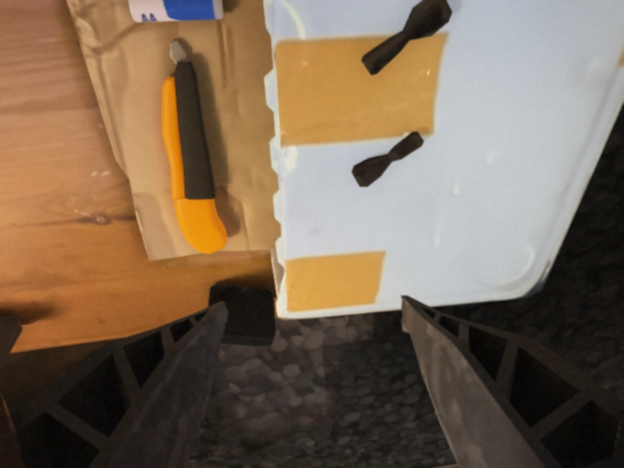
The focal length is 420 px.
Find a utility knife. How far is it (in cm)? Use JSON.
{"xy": [184, 96], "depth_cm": 26.1}
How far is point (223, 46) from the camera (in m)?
0.258
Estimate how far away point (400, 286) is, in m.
0.294
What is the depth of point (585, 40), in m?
0.206
